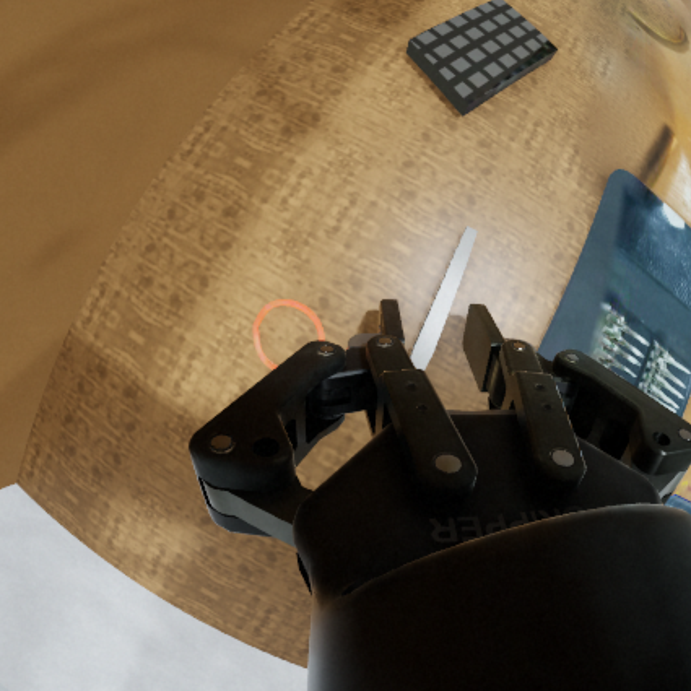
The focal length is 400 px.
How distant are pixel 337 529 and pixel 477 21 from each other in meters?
0.258

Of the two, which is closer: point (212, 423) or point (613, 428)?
point (212, 423)

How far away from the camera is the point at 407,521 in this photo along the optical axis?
6.9 centimetres

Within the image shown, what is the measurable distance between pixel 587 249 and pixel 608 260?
0.015 m

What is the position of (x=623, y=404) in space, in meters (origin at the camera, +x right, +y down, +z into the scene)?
(0.080, 0.019, 0.097)

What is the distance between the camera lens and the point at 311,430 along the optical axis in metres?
0.122

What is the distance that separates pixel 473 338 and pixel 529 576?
128 millimetres

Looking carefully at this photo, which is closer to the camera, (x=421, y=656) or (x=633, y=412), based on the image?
(x=421, y=656)

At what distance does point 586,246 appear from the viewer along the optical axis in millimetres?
177

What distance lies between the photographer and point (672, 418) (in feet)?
0.282

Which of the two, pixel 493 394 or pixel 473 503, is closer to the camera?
pixel 473 503

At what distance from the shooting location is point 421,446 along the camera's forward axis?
0.078 meters

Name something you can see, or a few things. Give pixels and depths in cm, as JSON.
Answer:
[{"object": "screwdriver bit case", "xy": [641, 260], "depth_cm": 17.6}, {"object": "metal prying tweezers", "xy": [431, 329], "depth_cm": 17.3}, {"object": "black rectangular block", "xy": [482, 52], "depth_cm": 17.1}]

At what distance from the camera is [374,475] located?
8.0 cm

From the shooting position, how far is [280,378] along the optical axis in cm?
10.6

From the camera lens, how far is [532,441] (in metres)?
0.079

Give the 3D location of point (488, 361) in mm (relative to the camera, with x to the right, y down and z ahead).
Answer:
(50, 6, 135)

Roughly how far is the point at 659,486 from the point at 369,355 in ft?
0.298
